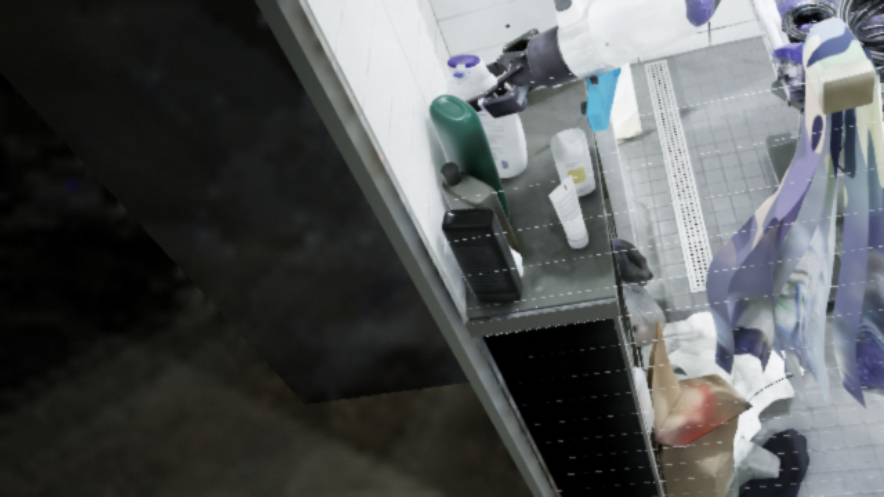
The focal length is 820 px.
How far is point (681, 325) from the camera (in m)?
2.044
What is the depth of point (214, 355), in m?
2.579
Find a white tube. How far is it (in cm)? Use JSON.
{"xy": [562, 206], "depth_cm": 110.0}
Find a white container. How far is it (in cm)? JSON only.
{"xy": [572, 156], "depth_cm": 115.9}
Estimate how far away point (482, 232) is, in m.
1.033
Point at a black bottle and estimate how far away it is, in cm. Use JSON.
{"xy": [485, 250], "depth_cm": 106.2}
